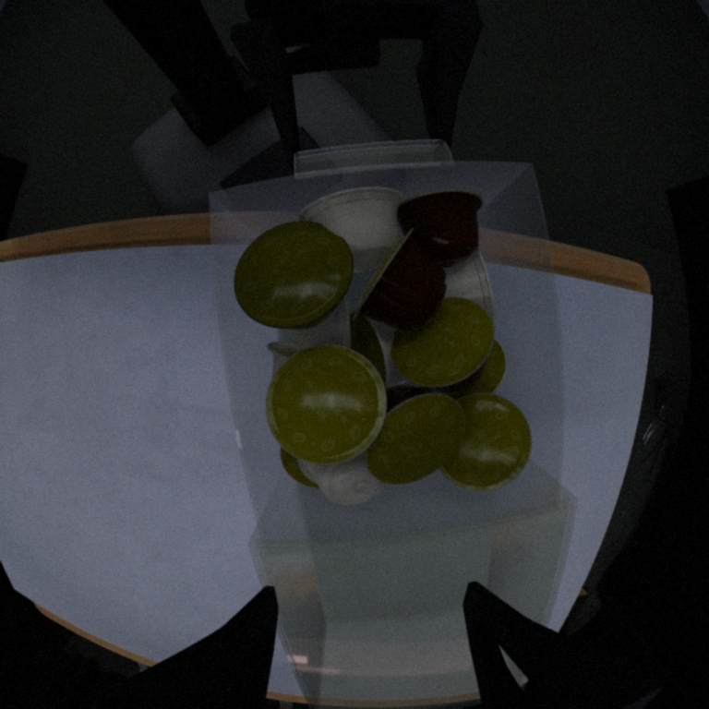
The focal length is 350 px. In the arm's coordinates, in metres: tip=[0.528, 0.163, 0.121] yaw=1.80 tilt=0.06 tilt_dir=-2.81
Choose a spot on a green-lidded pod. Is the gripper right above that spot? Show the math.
Green-lidded pod: at (309, 410)
Going straight down, the gripper lands at: (369, 546)
Error right in the picture ≈ -0.027 m
Error up in the picture ≈ 0.057 m
Picture right, in the arm's axes = (cos(yaw), sin(yaw)) = (cos(1.80), sin(1.80)) = (-0.227, 0.974)
Picture up, in the arm's axes = (-sin(yaw), cos(yaw)) = (-0.974, -0.227)
Move = error right × picture right + error up × picture up = -0.027 × (-0.227, 0.974) + 0.057 × (-0.974, -0.227) = (-0.049, -0.039) m
New position = tip + move = (0.528, 0.163) + (-0.049, -0.039) = (0.479, 0.124) m
Distance to move = √((-0.049)² + (-0.039)²) = 0.063 m
Lined up (within 0.02 m)? 0.063 ≥ 0.02, so no
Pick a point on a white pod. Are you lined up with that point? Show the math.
White pod: at (350, 212)
Going straight down, the gripper lands at: (369, 546)
Error right in the picture ≈ -0.008 m
Error up in the picture ≈ 0.147 m
Picture right, in the arm's axes = (cos(yaw), sin(yaw)) = (cos(1.80), sin(1.80)) = (-0.227, 0.974)
Picture up, in the arm's axes = (-sin(yaw), cos(yaw)) = (-0.974, -0.227)
Move = error right × picture right + error up × picture up = -0.008 × (-0.227, 0.974) + 0.147 × (-0.974, -0.227) = (-0.141, -0.041) m
New position = tip + move = (0.528, 0.163) + (-0.141, -0.041) = (0.387, 0.122) m
Distance to move = √((-0.141)² + (-0.041)²) = 0.147 m
Lined up (within 0.02 m)? 0.147 ≥ 0.02, so no
